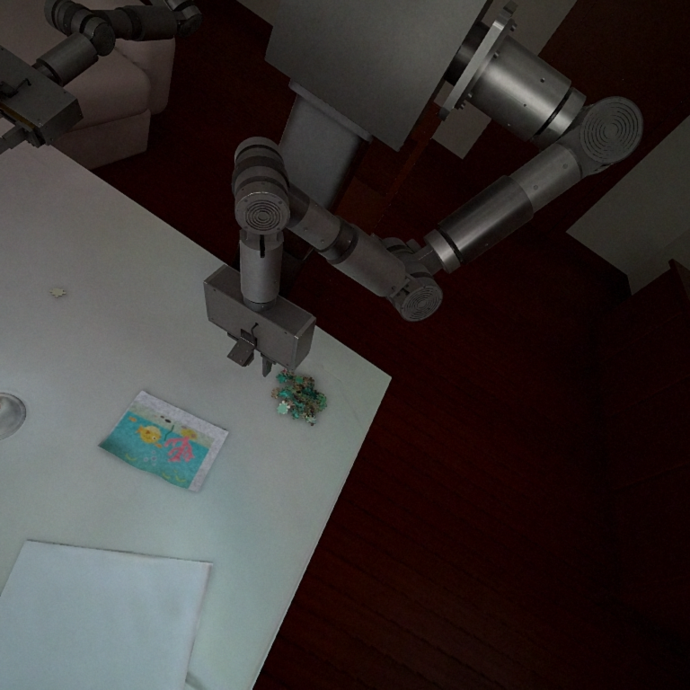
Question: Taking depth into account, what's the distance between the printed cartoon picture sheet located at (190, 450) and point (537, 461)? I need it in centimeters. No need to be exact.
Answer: 187cm.

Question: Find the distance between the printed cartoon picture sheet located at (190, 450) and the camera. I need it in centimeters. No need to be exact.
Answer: 63cm.

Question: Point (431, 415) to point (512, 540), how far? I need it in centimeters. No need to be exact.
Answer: 58cm.

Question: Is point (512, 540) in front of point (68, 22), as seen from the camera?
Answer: No.

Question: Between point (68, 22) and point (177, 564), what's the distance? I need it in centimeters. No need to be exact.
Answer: 90cm.

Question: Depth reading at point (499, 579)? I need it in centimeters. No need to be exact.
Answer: 160cm.

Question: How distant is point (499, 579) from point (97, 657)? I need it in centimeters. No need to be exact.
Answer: 151cm.

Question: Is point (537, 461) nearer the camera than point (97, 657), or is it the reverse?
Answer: Point (97, 657).

